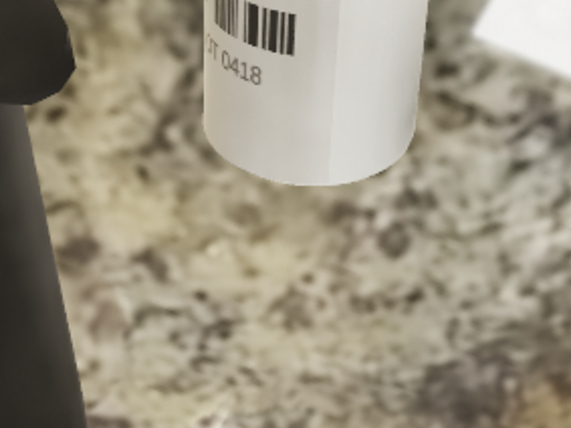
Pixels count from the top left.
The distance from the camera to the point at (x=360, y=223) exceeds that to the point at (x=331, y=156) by 47 mm.
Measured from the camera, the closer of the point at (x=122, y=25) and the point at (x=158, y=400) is the point at (x=122, y=25).
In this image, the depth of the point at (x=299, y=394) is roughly 278 mm.
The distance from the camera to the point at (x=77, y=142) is 247 mm.
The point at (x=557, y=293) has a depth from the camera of 259 mm.
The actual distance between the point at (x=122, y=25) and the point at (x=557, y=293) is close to 92 mm.
